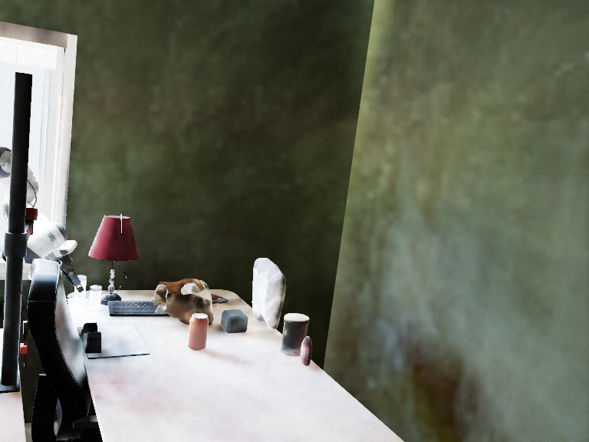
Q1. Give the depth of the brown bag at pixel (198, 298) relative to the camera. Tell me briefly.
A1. About 2.21 m.

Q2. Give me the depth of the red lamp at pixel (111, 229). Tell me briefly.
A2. About 2.26 m.

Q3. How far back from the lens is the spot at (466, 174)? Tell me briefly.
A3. 2.24 m.

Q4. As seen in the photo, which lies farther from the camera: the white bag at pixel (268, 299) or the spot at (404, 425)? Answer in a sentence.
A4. The spot at (404, 425) is the farther one.

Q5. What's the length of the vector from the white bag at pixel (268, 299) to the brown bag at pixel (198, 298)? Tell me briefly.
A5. approx 0.28 m

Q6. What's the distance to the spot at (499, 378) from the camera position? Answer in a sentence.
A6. I'd say 2.05 m.

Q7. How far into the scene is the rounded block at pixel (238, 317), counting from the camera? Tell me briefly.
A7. About 2.18 m.

